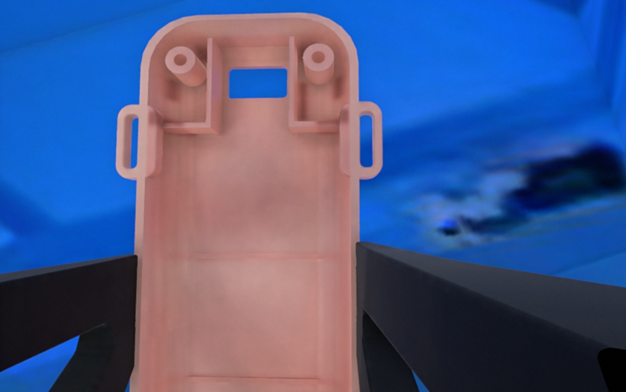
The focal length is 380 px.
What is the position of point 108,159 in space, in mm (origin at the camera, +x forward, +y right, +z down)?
(98, -53, -9)

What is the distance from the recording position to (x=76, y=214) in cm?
9.7

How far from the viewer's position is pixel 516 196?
0.320ft

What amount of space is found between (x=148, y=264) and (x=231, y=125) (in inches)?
1.29

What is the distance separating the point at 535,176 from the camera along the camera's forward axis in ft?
0.321

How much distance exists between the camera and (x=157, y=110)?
75 millimetres

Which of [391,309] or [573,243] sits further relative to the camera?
[573,243]

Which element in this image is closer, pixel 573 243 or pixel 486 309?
pixel 486 309

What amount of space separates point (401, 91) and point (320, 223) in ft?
0.144

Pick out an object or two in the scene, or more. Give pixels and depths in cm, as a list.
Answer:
- pink cover (203, 177): 8.2 cm

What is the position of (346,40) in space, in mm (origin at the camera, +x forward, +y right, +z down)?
(73, 6, -30)

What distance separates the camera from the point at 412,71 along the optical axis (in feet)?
0.328

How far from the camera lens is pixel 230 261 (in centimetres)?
8.0

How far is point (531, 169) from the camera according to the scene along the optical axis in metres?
0.098

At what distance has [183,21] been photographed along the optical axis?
7.5 centimetres

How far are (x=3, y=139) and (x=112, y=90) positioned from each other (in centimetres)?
3.1

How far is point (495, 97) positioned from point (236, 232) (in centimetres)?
7.4

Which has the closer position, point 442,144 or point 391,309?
point 391,309
